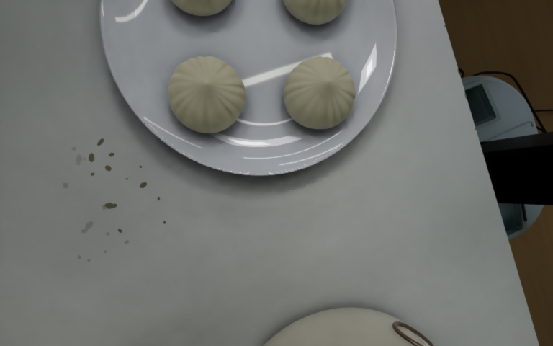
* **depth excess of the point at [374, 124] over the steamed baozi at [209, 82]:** 90 millimeters.
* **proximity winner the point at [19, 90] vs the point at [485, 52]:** The point at [19, 90].
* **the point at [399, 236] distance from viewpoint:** 379 millimeters.
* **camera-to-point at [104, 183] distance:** 325 millimeters.
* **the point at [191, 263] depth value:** 341 millimeters.
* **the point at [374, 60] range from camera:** 347 millimeters.
